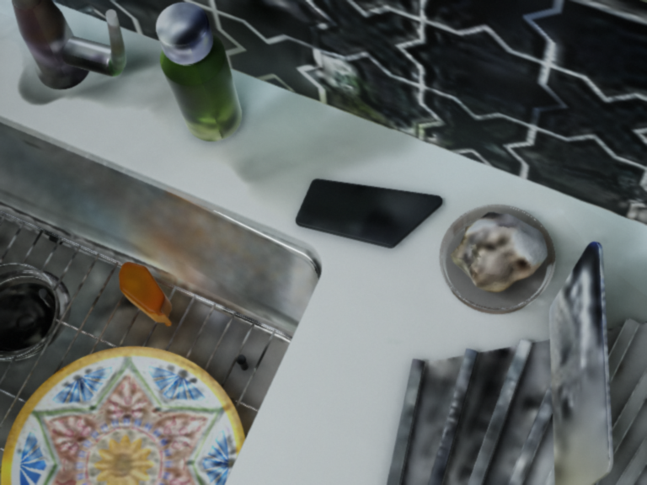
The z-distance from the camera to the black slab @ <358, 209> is 112.8 centimetres.
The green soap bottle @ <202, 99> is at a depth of 109.8 centimetres.
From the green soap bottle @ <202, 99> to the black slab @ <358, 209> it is 18.3 centimetres.
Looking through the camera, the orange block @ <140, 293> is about 129.9 centimetres away.
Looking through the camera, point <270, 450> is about 105.0 centimetres away.
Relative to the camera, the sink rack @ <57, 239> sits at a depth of 138.5 centimetres.
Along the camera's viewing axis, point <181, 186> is 116.0 centimetres out.
